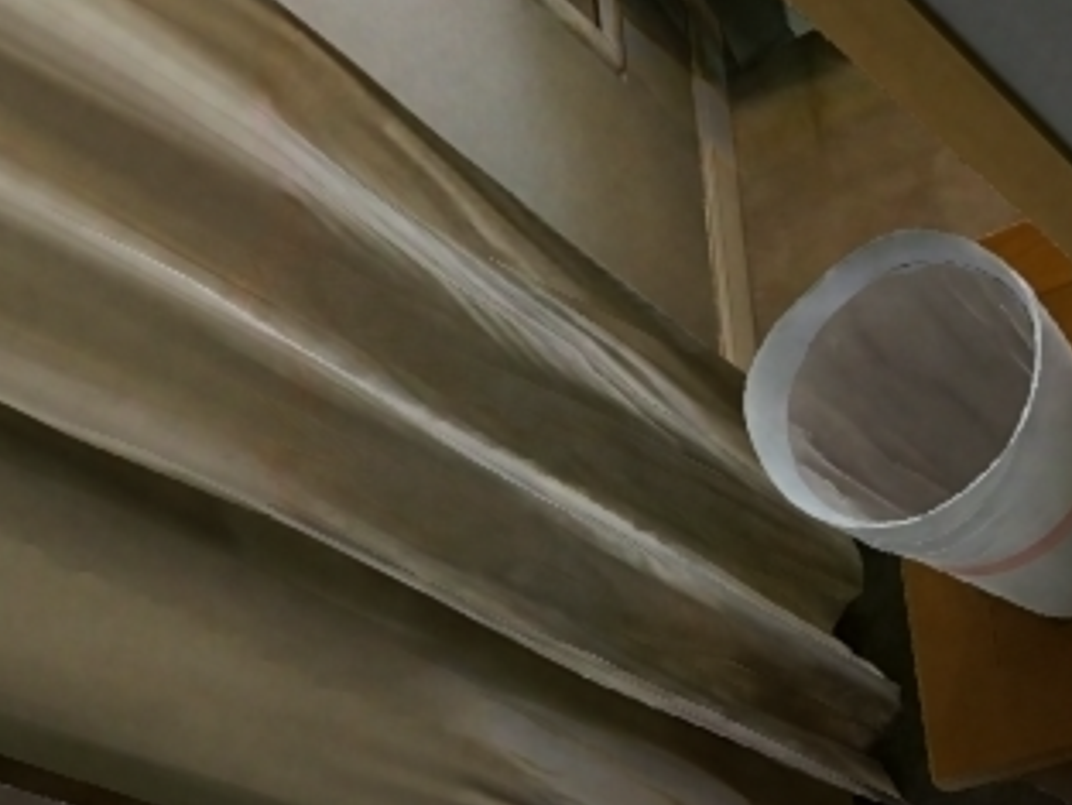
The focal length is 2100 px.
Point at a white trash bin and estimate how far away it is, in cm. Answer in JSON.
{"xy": [998, 426], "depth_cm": 177.2}
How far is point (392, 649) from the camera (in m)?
1.938
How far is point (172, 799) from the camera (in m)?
1.699
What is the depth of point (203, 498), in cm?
183.8
